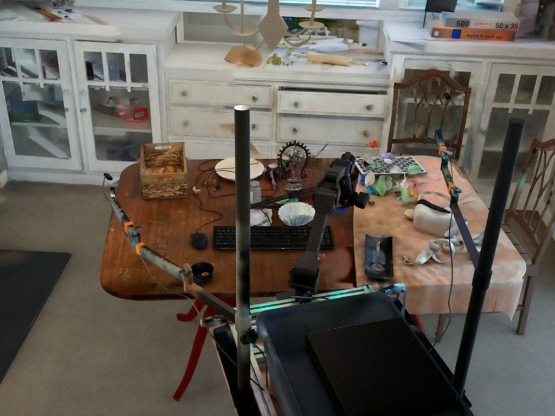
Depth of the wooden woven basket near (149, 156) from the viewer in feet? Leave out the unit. 9.9
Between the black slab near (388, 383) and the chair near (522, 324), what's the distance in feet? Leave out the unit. 6.4
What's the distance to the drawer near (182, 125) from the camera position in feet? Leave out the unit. 13.8
